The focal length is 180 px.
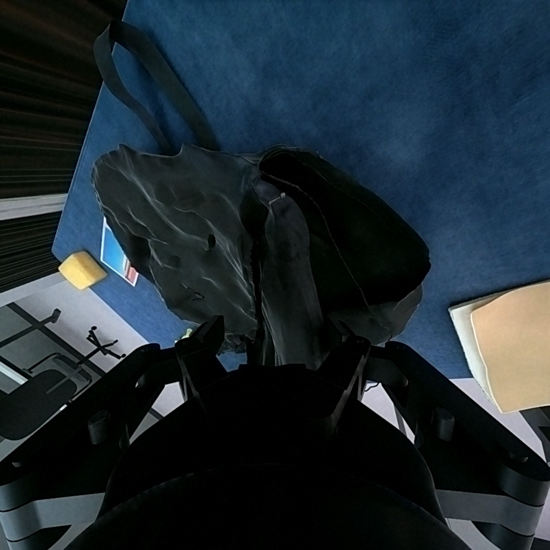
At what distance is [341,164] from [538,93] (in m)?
0.133

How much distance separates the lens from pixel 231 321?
0.998ft

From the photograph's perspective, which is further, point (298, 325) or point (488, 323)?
point (488, 323)

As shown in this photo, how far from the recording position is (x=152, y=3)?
0.534ft

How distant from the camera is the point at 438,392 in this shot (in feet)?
0.210

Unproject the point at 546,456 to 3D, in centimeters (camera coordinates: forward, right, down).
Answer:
(28.9, 44.6, 29.8)

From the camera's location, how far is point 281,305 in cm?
13.4

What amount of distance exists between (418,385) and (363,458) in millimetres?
43

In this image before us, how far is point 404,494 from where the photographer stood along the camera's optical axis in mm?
39

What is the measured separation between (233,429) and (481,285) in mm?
286

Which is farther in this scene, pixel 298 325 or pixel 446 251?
pixel 446 251

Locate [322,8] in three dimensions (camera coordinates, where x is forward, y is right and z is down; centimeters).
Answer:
(13.6, 3.7, -20.6)

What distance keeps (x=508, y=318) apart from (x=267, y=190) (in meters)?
0.293

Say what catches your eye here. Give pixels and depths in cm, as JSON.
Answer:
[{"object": "yellow sponge", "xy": [80, 264], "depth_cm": 38.0}, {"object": "black backpack", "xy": [254, 263], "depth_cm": 16.9}]

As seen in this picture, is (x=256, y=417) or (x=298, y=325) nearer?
(x=256, y=417)

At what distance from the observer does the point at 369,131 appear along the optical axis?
6.37 inches

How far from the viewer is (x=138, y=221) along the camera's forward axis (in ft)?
0.755

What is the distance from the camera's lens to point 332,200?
0.497 ft
